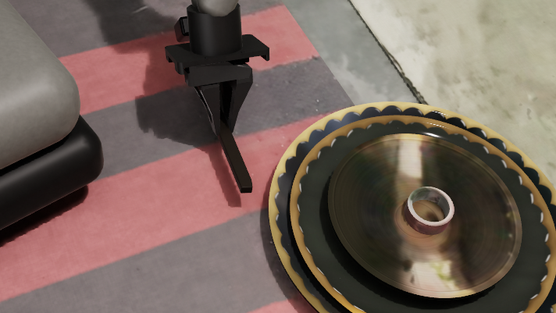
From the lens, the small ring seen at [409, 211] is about 780 mm away.
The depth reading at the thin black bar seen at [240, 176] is 772 mm.
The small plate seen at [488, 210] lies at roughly 799 mm from the camera.
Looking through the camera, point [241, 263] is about 758 mm away.
